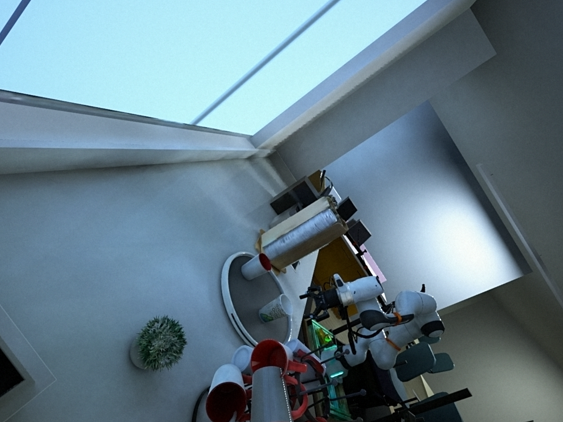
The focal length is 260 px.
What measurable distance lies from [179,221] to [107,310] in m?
0.444

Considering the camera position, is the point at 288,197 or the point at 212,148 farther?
the point at 288,197

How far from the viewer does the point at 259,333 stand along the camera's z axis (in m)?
1.036

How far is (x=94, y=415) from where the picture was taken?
51.6 cm

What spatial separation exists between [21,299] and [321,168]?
95.69 inches

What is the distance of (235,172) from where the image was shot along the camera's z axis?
1765 mm

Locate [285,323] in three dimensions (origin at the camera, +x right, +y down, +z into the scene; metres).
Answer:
(0.018, 0.528, 1.236)

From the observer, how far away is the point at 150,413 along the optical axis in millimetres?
597

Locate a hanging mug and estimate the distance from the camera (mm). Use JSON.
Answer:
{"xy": [262, 402], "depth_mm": 538}

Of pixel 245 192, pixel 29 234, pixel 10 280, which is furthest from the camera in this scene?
pixel 245 192

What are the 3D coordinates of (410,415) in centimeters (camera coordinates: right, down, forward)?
(50.6, 80.2, 103.4)

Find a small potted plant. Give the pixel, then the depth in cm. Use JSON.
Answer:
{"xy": [162, 346], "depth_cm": 59.6}

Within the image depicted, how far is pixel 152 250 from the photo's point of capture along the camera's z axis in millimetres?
844

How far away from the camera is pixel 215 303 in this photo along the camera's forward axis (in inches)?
37.69

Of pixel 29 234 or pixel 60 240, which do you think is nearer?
pixel 29 234

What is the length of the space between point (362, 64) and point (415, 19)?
1.302 feet

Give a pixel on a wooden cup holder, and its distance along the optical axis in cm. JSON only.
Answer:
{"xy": [279, 263], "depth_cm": 144.7}

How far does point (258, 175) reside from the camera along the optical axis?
2153 mm

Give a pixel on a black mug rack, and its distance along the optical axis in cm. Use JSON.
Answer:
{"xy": [334, 381], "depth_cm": 53.4}

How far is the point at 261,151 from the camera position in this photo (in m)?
2.247

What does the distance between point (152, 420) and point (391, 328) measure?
3.949 ft
